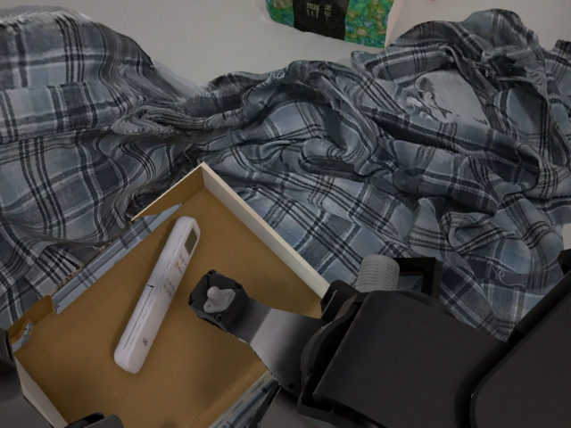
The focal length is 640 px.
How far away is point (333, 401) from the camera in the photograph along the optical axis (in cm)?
28.7

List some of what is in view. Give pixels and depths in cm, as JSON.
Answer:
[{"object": "long white case", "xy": [163, 274], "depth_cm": 55.5}]

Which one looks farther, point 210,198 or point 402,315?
point 210,198

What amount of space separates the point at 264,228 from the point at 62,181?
0.581 feet

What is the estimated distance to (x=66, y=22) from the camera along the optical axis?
1.471ft

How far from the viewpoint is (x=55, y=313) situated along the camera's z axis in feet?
1.911

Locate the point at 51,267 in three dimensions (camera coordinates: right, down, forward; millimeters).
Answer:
(-192, 43, 526)

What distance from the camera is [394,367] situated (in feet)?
0.922

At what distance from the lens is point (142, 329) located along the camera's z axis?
53.6 cm

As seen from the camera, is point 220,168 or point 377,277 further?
point 220,168

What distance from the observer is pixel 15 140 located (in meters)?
0.431

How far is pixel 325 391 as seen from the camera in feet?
0.948

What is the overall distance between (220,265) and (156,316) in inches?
3.10

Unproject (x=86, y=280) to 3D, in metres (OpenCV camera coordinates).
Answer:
(-0.180, 0.060, 0.582)

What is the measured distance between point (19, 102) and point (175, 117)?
0.155m

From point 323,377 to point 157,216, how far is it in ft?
1.120

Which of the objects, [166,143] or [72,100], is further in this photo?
[166,143]

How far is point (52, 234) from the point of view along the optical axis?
495 millimetres
